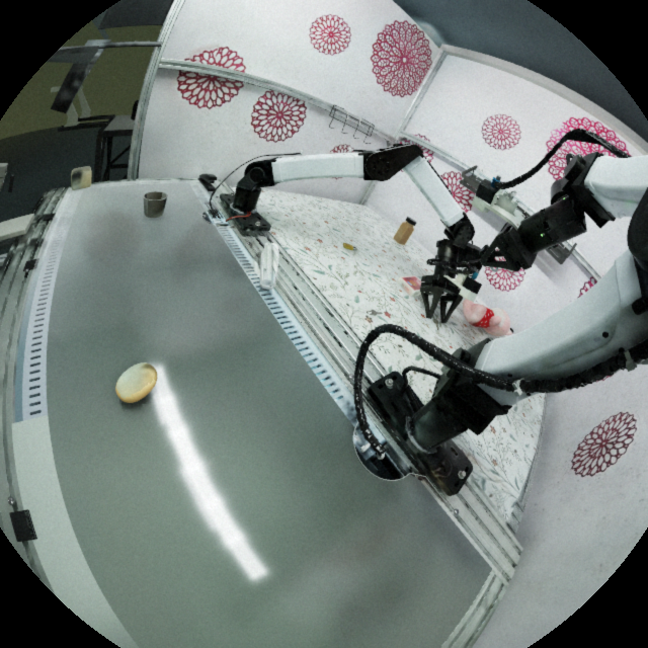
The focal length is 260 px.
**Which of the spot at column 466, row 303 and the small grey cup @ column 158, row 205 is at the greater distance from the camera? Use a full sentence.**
Of the spot at column 466, row 303 and the small grey cup @ column 158, row 205, the more remote from the camera is the spot at column 466, row 303.

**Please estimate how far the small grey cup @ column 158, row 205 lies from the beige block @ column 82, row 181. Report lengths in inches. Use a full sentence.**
Measured point to point, the small grey cup @ column 158, row 205 and the beige block @ column 82, row 181 are 13 inches apart.

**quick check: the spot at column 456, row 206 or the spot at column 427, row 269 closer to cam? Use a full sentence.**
Between the spot at column 456, row 206 and the spot at column 427, row 269, the lens is nearest to the spot at column 456, row 206.

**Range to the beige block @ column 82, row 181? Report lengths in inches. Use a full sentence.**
The picture puts the beige block @ column 82, row 181 at a depth of 17 inches.

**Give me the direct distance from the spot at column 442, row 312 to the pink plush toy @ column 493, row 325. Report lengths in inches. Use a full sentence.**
Measured point to point, the spot at column 442, row 312 and the pink plush toy @ column 493, row 325 are 8 inches apart.

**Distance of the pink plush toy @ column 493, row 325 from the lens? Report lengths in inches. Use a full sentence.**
The z-distance from the camera to the pink plush toy @ column 493, row 325 is 26 inches.

